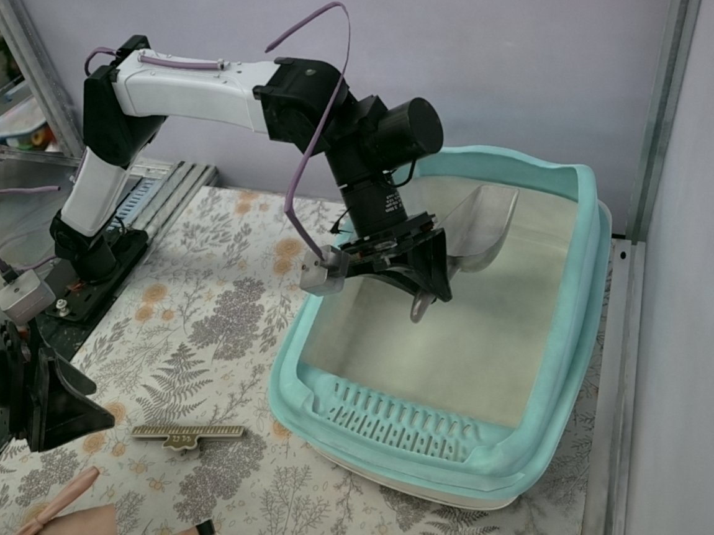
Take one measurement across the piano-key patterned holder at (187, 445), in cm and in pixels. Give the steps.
Physical size: about 4.4 cm
Edge pixels: (187, 425), (187, 459)
Size in the image = 459 - 425 = 34 px
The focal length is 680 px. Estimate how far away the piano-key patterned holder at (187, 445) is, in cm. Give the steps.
Depth = focal length * physical size / size in the image = 680 * 4.4 / 34 = 88.0 cm
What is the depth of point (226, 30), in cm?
106.1
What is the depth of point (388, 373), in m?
0.880
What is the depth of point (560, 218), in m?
0.960
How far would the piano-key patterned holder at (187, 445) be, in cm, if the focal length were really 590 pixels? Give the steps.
Depth = focal length * physical size / size in the image = 590 * 4.4 / 34 = 76.4 cm
